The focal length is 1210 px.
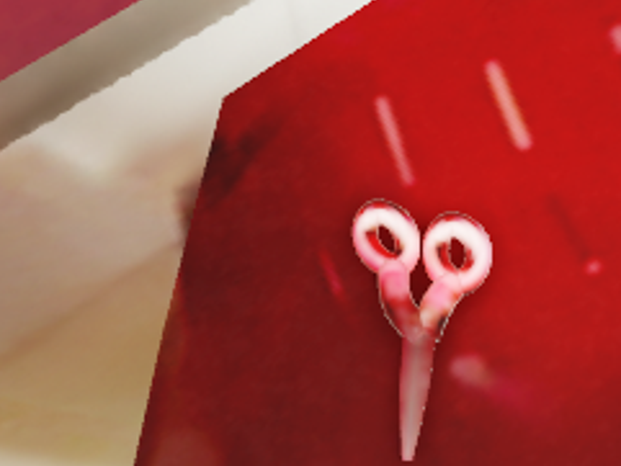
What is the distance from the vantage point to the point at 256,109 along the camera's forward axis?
0.562m

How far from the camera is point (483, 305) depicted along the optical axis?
49.6 centimetres

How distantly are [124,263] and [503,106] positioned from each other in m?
0.208

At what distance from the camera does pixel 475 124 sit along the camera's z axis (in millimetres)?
541

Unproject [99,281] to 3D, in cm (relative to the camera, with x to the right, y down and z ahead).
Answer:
(-10.6, 2.4, 61.1)

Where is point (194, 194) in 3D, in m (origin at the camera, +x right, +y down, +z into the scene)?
(-0.058, -0.020, 0.609)

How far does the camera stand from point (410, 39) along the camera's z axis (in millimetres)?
570

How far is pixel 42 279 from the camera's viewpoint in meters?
0.581

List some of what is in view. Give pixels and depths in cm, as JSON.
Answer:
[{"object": "small pink scissors", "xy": [392, 276], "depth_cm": 49.5}]

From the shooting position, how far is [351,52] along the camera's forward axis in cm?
57.1

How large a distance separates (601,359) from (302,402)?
0.120 meters

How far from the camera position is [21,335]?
60.3 cm

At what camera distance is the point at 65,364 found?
0.645 m
